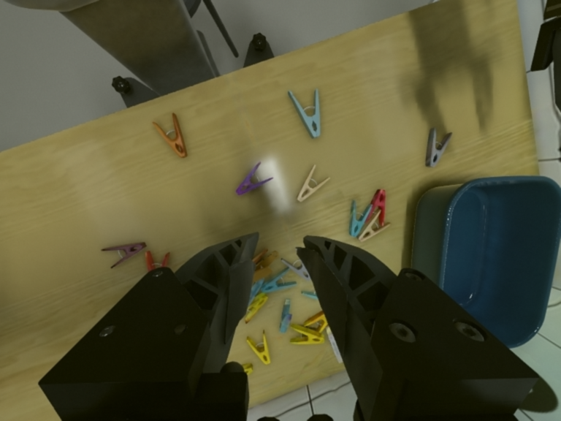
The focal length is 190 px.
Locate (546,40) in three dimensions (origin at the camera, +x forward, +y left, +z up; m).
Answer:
(0.143, -0.200, 0.128)

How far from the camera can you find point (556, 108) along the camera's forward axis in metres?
0.273

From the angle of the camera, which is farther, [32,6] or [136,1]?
[136,1]

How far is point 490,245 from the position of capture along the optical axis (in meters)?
0.306

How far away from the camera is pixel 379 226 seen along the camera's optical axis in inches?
11.66

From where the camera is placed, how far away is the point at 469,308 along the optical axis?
322 mm

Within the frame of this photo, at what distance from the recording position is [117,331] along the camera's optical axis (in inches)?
1.59

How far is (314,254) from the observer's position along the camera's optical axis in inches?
3.63

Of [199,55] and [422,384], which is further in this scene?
[199,55]

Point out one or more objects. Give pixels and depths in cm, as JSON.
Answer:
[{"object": "red clothespin", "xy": [379, 202], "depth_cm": 28.4}, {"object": "grey clothespin", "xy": [431, 161], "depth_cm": 28.2}, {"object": "beige clothespin", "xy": [367, 229], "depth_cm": 28.9}, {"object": "orange-brown clothespin", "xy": [178, 143], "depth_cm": 25.0}, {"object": "pale blue clothespin", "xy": [307, 123], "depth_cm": 25.7}, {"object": "dark purple clothespin", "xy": [124, 247], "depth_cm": 26.4}]

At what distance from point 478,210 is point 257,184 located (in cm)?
35.9

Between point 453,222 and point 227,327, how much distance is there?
38.6 cm

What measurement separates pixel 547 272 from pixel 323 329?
31.2cm

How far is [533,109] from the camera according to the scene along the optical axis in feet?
0.965

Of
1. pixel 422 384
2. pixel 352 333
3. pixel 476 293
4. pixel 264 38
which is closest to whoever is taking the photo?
pixel 422 384

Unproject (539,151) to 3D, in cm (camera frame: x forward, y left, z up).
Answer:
(30.4, -41.5, 9.4)

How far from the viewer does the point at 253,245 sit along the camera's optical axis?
0.114 metres

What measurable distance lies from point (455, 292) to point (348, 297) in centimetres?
40.3
